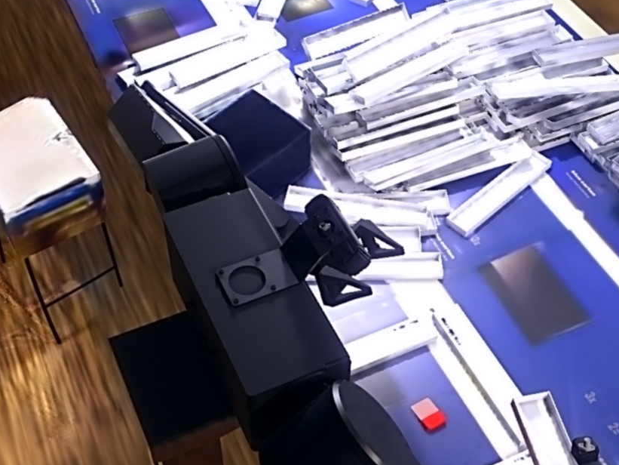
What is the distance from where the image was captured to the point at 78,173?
2.227 meters

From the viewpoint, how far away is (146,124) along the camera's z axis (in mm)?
1271

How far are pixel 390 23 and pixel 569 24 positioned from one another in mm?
504

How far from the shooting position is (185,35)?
2325mm

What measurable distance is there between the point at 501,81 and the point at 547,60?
4.95 inches

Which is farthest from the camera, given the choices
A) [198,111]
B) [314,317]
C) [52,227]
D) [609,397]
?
[52,227]

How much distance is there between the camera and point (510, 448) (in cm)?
158.2

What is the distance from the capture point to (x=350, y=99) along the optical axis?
1923mm

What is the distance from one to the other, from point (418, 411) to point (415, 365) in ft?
0.317

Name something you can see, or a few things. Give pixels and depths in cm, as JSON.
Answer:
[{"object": "long white box", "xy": [470, 217], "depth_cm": 192.7}]

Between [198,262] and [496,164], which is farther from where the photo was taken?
[496,164]

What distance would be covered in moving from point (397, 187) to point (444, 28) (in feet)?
1.290

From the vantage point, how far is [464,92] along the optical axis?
80.40 inches

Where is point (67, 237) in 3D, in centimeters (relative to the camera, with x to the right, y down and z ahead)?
(-62.6, 1.3, 232.6)

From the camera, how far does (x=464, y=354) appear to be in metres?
1.682

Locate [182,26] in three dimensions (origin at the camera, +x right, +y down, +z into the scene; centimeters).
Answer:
(-33.2, -53.8, 234.9)

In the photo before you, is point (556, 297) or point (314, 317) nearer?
point (314, 317)

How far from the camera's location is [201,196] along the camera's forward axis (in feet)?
3.516
